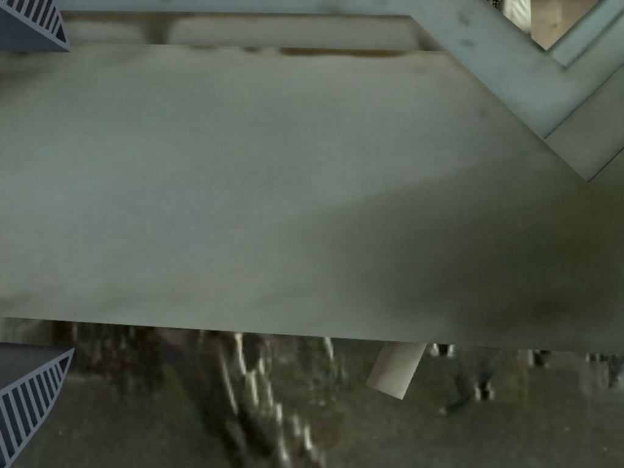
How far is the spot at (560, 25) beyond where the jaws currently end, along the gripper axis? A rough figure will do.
4 centimetres
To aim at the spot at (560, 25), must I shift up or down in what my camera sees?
up
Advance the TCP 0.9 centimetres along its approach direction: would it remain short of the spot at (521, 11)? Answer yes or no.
yes
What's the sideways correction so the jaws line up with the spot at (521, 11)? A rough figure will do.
15 centimetres right
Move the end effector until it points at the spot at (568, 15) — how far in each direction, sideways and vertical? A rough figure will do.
17 centimetres right; 7 centimetres up
